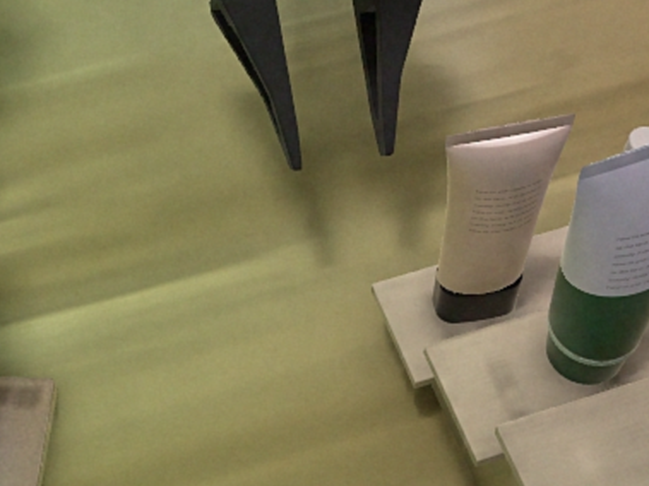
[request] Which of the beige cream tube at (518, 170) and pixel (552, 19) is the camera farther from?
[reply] Pixel (552, 19).
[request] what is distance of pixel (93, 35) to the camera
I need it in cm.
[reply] 68.4 cm.
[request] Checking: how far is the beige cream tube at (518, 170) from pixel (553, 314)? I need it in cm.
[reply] 5.2 cm.
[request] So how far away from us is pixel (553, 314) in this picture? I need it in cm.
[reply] 46.3 cm.
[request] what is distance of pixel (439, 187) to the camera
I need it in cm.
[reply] 63.3 cm.
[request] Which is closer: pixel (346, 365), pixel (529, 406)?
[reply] Pixel (529, 406).
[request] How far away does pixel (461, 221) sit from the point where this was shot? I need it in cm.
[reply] 48.2 cm.
